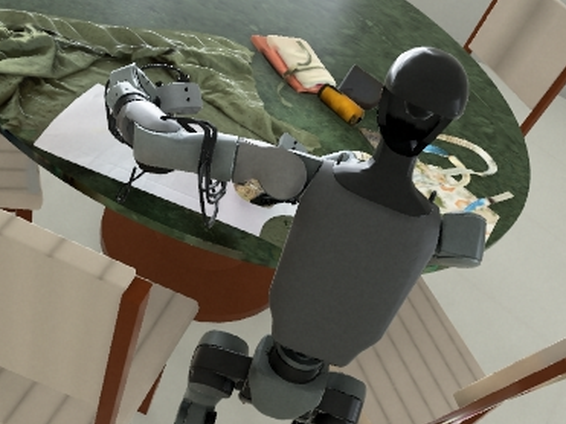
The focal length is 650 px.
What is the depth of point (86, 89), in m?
1.298
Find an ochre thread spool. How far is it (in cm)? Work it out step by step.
Location: (354, 118)
Edge pixels: (320, 88), (360, 121)
Apparent size = √((360 − 320)² + (121 − 88)²) = 52 px
True size ≈ 12.7 cm
Depth = focal length × true size ÷ apparent size = 650 × 12.7 ÷ 52 = 158.8 cm
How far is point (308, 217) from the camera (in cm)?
90.6
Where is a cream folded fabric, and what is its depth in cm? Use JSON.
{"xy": [290, 48], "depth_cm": 163.3}
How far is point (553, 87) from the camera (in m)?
2.233
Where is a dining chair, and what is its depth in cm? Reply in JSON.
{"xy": [423, 398], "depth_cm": 155.1}
